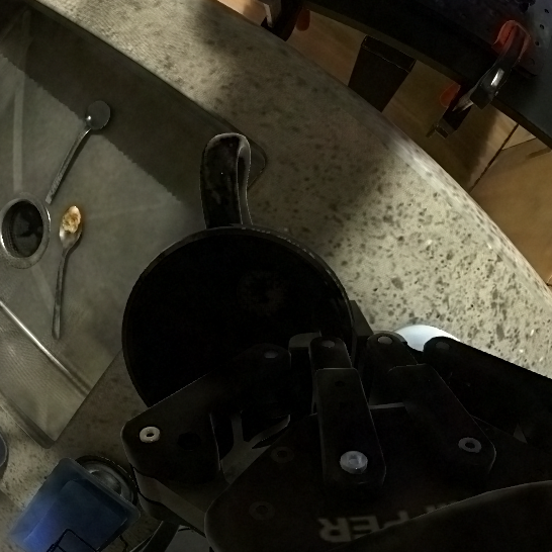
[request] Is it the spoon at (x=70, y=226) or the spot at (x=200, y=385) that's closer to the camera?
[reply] spot at (x=200, y=385)
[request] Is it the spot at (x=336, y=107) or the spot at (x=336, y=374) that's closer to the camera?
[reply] spot at (x=336, y=374)
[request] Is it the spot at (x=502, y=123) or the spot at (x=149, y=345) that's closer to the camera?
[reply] spot at (x=149, y=345)
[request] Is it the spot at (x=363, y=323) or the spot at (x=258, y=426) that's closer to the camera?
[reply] spot at (x=258, y=426)
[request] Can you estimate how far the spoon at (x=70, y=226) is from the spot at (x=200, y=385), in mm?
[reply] 450
